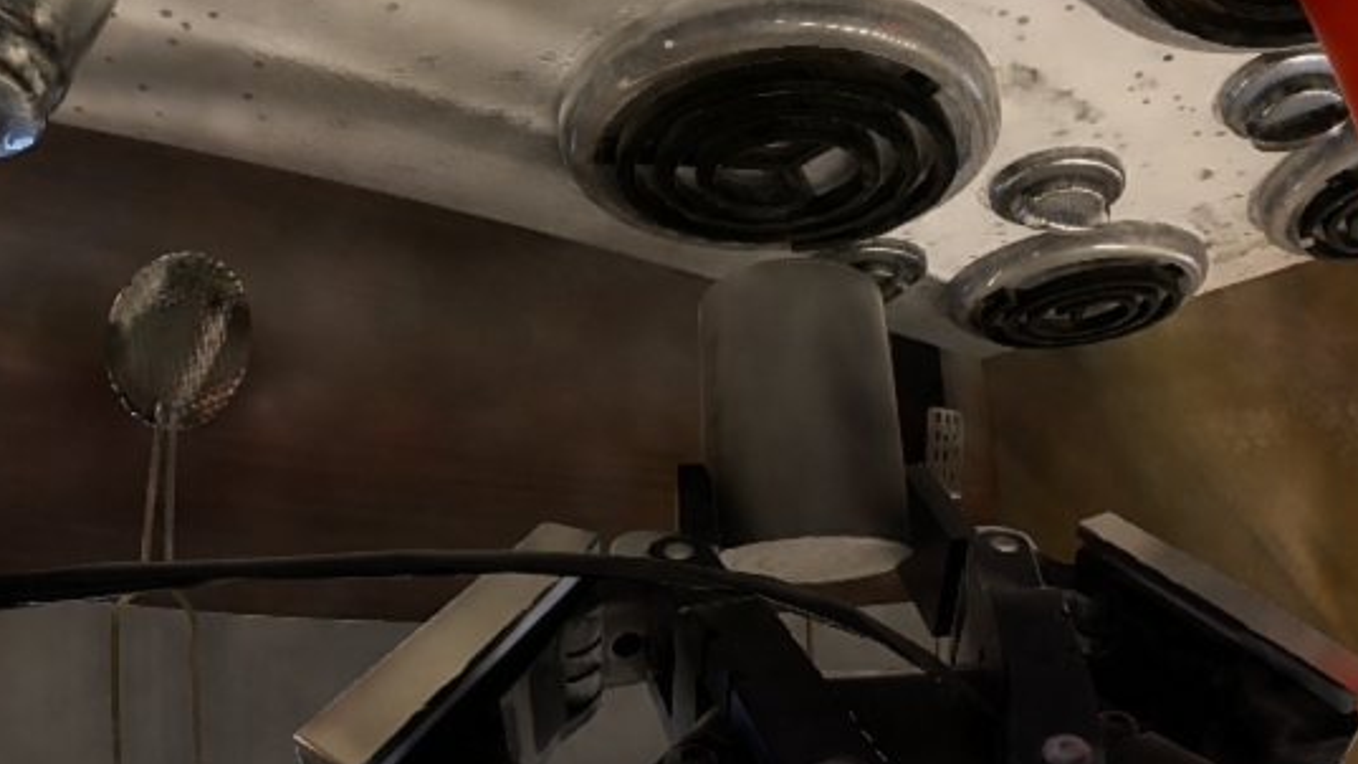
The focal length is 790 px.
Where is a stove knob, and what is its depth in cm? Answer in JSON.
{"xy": [1068, 201], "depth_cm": 24.4}
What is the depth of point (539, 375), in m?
0.28
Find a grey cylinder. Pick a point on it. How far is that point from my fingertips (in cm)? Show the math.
Where the fingertips would meet: at (799, 495), depth: about 16.9 cm
Grey cylinder: at (835, 492), depth: about 14.1 cm
Ahead = object depth - fingertip depth = 14.1 - 16.9 = -2.8 cm
Right of the fingertips: about 0.2 cm
Down from the fingertips: about -0.4 cm
Straight-line distance = sqrt(ahead^2 + right^2 + down^2) = sqrt((-2.8)^2 + 0.2^2 + (-0.4)^2) = 2.8 cm
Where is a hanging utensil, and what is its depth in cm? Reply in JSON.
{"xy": [195, 299], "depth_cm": 16.2}
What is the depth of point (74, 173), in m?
0.20
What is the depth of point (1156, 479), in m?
0.36
